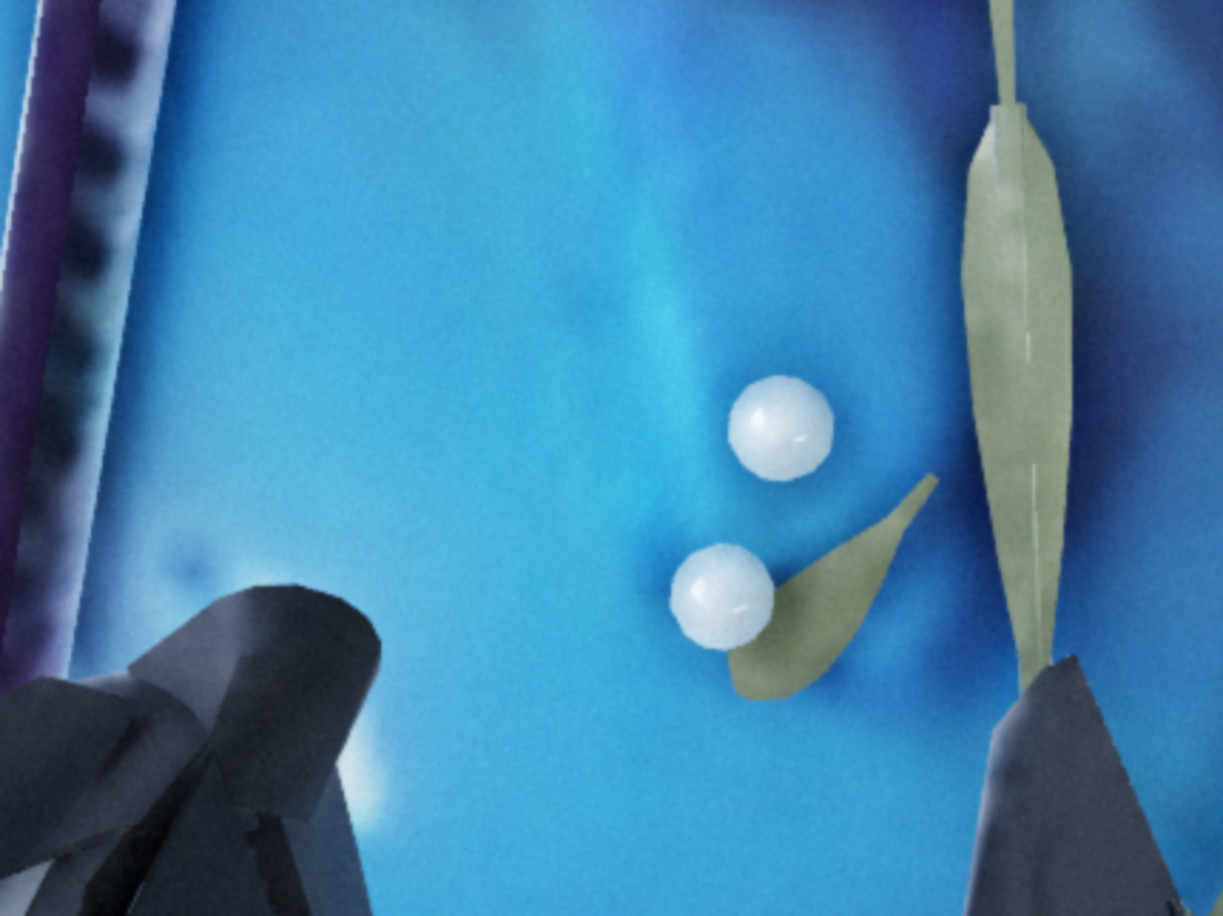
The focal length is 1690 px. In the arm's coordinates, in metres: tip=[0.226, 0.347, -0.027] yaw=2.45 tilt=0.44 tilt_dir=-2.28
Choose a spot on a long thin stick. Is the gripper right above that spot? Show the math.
Long thin stick: pixel (58, 251)
Going straight down, the gripper lands at: (728, 488)
Error right in the image ≈ -0.059 m
Error up in the image ≈ 0.025 m
Image right, in the arm's axes = (cos(yaw), sin(yaw)) = (cos(2.45), sin(2.45)) = (-0.770, 0.638)
Image up, in the arm's axes = (-sin(yaw), cos(yaw)) = (-0.638, -0.770)
Move = error right × image right + error up × image up = -0.059 × (-0.770, 0.638) + 0.025 × (-0.638, -0.770) = (0.029, -0.057) m
Target = tip + move = (0.226, 0.347) + (0.029, -0.057) = (0.255, 0.290) m
Distance to move = √(0.029² + (-0.057)²) = 0.064 m
Lined up (within 0.02 m)? 0.064 ≥ 0.02, so no
